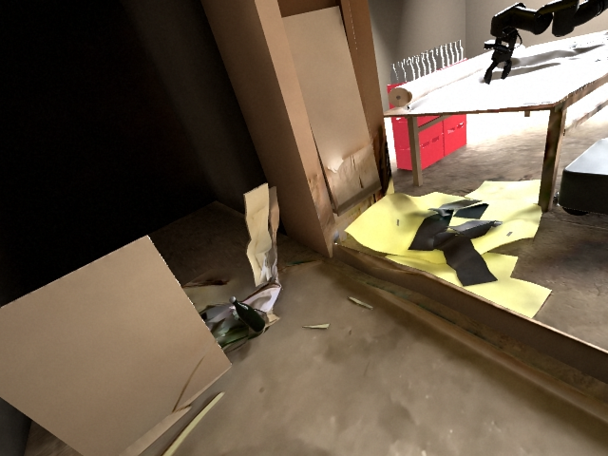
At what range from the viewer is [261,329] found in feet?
5.25

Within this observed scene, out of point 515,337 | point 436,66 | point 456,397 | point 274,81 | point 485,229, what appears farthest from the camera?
point 436,66

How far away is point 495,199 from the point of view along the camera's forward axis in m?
2.10

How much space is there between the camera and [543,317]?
1.23 metres

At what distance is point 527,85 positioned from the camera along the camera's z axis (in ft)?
6.00

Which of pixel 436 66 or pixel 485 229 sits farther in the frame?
pixel 436 66

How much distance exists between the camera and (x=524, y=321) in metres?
1.12

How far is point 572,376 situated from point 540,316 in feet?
0.92

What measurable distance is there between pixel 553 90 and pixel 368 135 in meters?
1.04

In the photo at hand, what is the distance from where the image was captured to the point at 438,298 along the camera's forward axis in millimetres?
1448

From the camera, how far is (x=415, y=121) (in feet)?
7.84

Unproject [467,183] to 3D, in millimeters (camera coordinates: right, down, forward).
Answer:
(1440, -388, 2449)

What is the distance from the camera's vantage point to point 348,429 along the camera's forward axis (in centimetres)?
106.7

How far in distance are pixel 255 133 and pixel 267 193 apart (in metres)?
0.62

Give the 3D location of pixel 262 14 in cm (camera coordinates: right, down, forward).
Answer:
(-20.3, -104.6, 136.6)

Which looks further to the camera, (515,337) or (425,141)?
(425,141)

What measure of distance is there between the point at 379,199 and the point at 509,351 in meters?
1.37

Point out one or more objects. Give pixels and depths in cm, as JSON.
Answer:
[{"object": "white sheet", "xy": [489, 97], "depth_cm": 184.2}, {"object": "yellow sheets", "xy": [391, 237], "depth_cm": 201.2}, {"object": "black fabric offcuts", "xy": [425, 239], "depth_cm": 190.3}]
